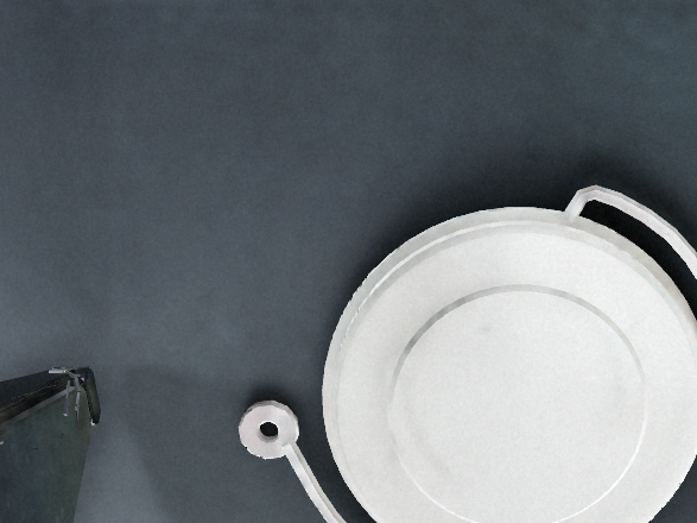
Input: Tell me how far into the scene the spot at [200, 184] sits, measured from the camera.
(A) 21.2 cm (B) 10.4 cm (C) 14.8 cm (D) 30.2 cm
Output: (B) 10.4 cm
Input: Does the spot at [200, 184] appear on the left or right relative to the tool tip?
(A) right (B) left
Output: (B) left
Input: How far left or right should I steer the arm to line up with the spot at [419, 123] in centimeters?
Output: Left: 1.0 cm.
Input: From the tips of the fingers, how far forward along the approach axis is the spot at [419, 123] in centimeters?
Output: 1.1 cm.
